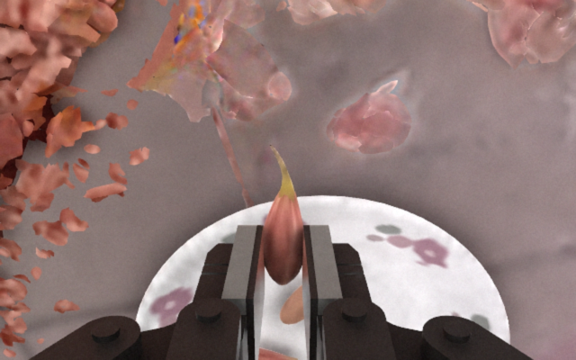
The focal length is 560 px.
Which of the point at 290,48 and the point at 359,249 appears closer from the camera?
the point at 290,48

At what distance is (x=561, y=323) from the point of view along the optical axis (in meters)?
0.25

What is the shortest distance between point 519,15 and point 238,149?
11.4cm

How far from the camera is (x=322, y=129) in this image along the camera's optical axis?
0.21m

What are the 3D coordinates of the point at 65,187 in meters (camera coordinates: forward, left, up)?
(0.226, 0.091, -0.003)

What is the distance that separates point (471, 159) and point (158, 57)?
0.413 feet

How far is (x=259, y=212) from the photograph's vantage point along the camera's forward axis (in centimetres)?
20.3

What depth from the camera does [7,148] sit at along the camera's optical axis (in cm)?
20.9

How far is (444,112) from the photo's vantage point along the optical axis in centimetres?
21.2

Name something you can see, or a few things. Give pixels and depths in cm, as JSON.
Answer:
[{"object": "reddish garlic clove", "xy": [277, 230], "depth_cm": 14.2}]

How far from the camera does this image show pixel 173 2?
0.20 m

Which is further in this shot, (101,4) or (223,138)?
(223,138)

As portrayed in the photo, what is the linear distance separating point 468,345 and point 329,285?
3.1cm

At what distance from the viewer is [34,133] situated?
0.22 metres

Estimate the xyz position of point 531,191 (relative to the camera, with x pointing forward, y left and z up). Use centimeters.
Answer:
(22.4, -9.8, -0.5)

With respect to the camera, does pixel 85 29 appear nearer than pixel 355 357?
No

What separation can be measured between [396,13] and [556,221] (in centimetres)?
11.0

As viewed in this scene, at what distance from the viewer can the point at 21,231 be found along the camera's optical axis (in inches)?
9.24
